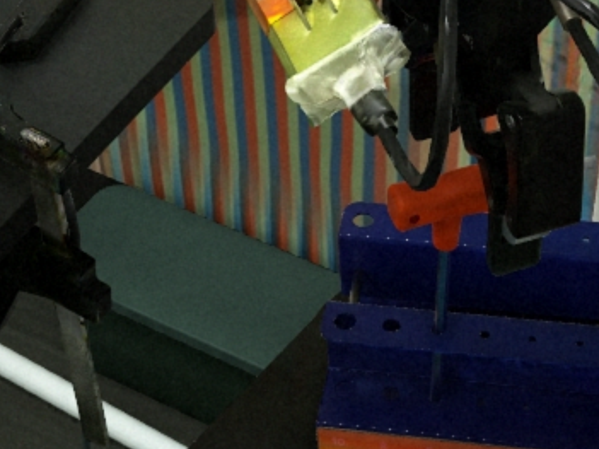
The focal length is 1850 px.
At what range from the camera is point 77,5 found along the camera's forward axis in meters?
1.14

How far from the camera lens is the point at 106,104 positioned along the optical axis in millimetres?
1073

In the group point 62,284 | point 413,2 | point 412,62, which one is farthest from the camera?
point 62,284

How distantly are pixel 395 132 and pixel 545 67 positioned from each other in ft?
3.82

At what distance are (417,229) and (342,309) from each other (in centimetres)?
6.5

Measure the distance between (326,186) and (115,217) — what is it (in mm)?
291

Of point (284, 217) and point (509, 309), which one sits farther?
point (284, 217)

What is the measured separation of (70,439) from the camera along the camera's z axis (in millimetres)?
2167

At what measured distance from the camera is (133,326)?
2.11 metres

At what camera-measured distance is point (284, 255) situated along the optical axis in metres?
2.13

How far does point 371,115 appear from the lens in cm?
60.5

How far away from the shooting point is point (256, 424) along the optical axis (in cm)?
91.6

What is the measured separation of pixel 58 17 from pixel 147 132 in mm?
1032

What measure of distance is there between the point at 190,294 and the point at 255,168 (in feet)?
0.53

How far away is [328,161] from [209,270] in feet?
0.70

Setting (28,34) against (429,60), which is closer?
(429,60)

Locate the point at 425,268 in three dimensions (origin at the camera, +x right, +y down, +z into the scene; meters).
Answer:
(0.062, 0.022, 0.902)

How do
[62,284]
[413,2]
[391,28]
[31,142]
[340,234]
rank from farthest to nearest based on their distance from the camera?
[62,284] > [31,142] > [340,234] > [413,2] > [391,28]

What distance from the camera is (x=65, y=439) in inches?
85.34

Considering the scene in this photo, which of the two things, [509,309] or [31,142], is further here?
[31,142]

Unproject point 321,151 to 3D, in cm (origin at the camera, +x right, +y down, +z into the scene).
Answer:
(2.4, -7.9, 199.9)

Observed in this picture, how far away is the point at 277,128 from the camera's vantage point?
79.38 inches

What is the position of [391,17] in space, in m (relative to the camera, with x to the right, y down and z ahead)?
(0.039, -0.088, 0.793)
